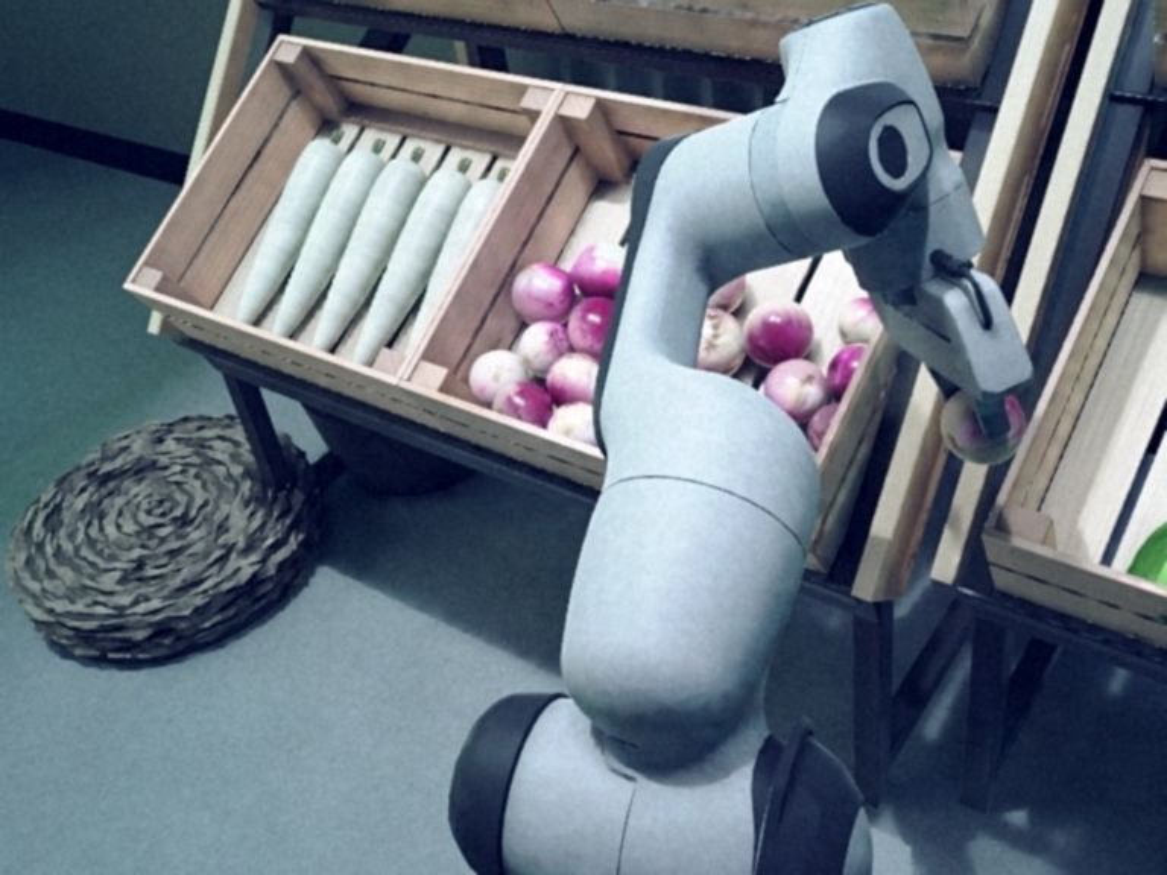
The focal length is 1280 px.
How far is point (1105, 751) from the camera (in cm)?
141.6
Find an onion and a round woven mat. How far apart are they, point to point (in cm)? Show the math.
Onion: at (784, 327), depth ≈ 119.4 cm
Round woven mat: at (202, 547), depth ≈ 174.1 cm
Gap across the image ≈ 74.8 cm
Depth gap = 174.1 - 119.4 = 54.7 cm
Distance = √(gap across the image² + depth gap²) = √(74.8² + 54.7²) = 92.7 cm
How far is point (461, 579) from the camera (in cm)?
176.1
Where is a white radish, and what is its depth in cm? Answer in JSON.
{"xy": [353, 269], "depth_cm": 147.7}
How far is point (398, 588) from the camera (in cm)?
176.4
